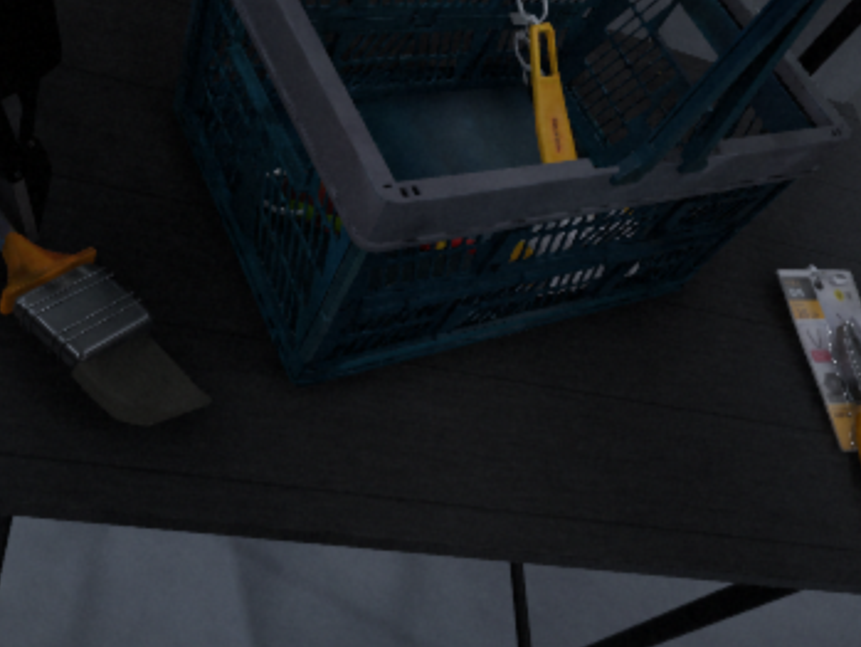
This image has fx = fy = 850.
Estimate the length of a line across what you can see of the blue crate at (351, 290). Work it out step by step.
Actual size ~ 35.9 cm
Opposite edges: (180, 126), (828, 100)
Size in pixels = sqrt((828 - 180)**2 + (126 - 100)**2) = 649 px
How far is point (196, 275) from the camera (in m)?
0.453
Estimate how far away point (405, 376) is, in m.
0.469
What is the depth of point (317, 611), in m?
1.271
